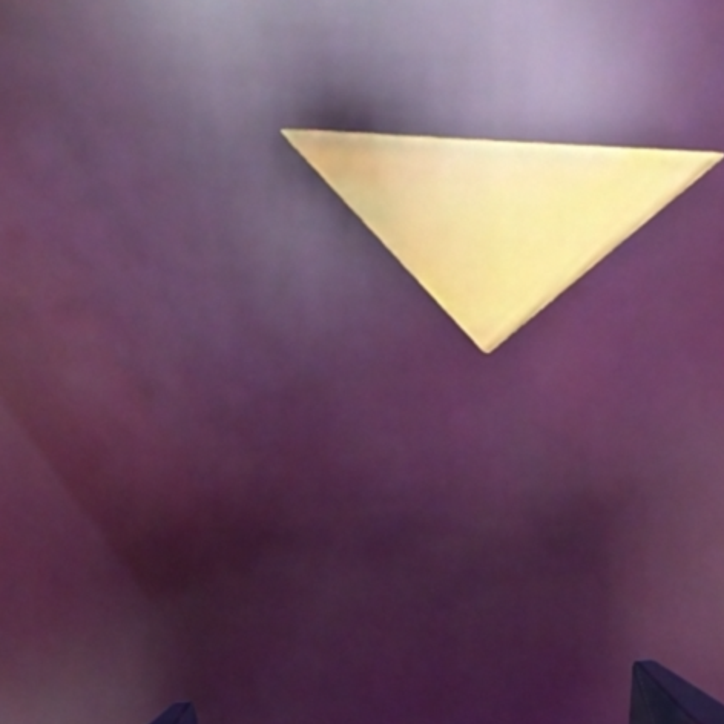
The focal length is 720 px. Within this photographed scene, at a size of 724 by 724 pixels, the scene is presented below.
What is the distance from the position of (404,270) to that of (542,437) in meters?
0.040

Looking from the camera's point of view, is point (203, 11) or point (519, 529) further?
point (519, 529)

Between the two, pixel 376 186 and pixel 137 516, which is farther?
pixel 137 516

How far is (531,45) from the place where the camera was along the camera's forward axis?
0.361ft

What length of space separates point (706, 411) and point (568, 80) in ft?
0.207

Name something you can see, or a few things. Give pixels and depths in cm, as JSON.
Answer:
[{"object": "yellow triangle", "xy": [503, 204], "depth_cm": 11.4}]

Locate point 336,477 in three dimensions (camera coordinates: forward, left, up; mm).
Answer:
(134, 5, -22)

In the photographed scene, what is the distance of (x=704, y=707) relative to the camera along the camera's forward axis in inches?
3.23

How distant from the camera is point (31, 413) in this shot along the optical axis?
0.130 metres

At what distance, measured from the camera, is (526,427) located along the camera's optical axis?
0.428 ft

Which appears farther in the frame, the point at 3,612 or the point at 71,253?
the point at 3,612

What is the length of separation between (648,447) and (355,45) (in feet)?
0.281

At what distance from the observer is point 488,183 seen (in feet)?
0.370

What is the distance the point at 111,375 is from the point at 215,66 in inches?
2.12

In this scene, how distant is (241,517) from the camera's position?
0.137m

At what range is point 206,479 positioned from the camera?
13.4 cm

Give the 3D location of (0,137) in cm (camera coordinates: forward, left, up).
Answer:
(11.5, 5.5, 3.4)

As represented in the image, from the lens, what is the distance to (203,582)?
14.2 centimetres
